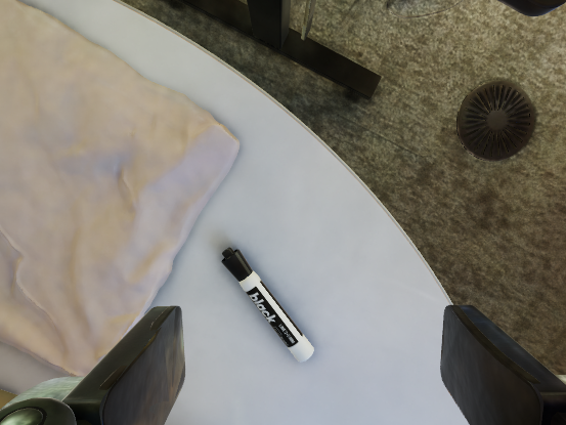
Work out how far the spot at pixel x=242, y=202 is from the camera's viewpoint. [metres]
The camera is 0.318 metres from the spot at pixel x=242, y=202.
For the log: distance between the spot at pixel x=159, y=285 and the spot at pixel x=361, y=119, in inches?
Estimated: 32.6 inches.
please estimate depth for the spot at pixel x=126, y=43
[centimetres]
Roughly 30.1 centimetres.
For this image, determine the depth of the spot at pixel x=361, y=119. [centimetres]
The camera is 100.5 centimetres from the spot at pixel x=361, y=119.
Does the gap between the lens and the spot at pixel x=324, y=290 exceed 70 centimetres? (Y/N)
N.
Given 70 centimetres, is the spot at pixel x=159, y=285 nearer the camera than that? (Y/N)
Y.
